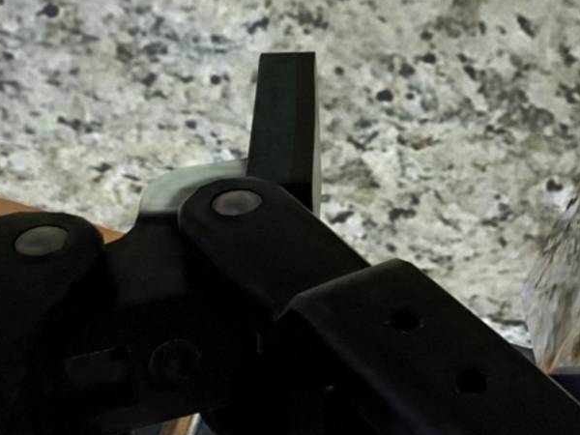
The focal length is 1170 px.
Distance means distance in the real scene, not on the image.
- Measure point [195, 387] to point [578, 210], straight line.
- ~33.2 centimeters
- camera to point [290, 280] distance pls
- ~10.3 centimeters
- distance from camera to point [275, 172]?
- ~12.6 centimeters
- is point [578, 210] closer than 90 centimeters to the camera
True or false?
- True
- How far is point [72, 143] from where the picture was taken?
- ~43.7 centimeters
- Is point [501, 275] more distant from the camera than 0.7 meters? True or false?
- False
